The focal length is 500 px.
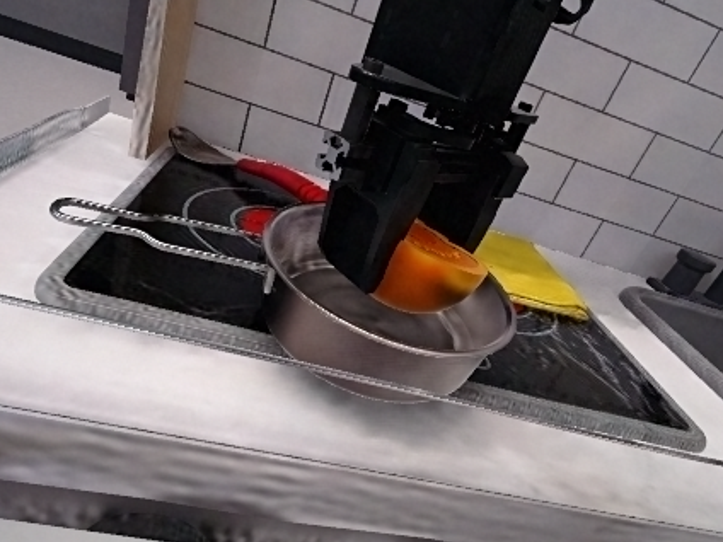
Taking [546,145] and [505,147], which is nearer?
[505,147]

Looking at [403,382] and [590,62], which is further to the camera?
[590,62]

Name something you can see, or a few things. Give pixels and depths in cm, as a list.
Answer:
- halved orange fruit [430, 258]: 15.5 cm
- red handled spoon [292, 181]: 29.0 cm

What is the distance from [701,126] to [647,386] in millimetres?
247

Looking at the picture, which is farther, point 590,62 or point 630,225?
point 630,225

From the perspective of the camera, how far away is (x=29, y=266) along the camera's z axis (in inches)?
6.72

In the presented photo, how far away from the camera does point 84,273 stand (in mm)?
171

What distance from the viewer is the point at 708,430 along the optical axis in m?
0.238

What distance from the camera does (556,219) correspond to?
1.359ft

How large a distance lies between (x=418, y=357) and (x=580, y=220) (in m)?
0.320

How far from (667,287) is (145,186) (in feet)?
1.320

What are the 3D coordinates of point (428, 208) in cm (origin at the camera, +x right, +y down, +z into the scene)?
(2.6, -2.4, 19.9)

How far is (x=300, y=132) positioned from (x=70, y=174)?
165 mm

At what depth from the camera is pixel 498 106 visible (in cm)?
15.8

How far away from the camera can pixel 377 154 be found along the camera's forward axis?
14.0 centimetres

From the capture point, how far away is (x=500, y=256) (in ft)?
1.069

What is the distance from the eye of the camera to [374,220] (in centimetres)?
15.9

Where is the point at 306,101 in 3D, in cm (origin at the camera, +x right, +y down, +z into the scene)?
(-3.9, -11.9, 35.4)
